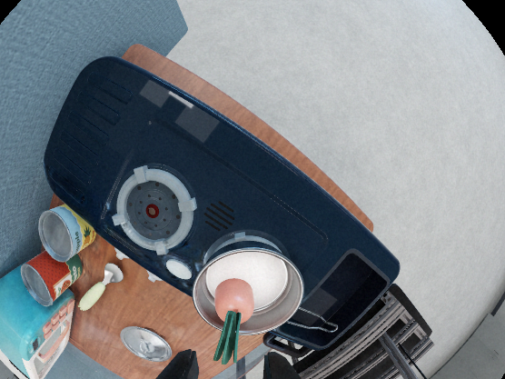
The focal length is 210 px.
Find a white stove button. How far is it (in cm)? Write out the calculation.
Position in the image: (177, 268)
Edges: (167, 261), (191, 277)
Size in the image = √((191 − 167)² + (277 − 261)²) = 29 px
Physical size ≈ 2.9 cm
Depth = focal length × physical size / size in the image = 210 × 2.9 / 29 = 21.0 cm
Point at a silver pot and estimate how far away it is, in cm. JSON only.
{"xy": [287, 284], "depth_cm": 20.3}
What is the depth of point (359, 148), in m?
0.876
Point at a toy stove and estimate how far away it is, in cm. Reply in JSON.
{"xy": [157, 196], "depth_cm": 18.6}
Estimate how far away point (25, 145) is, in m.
0.139
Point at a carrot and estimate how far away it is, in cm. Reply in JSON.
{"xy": [228, 301], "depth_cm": 16.9}
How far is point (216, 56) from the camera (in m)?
0.756
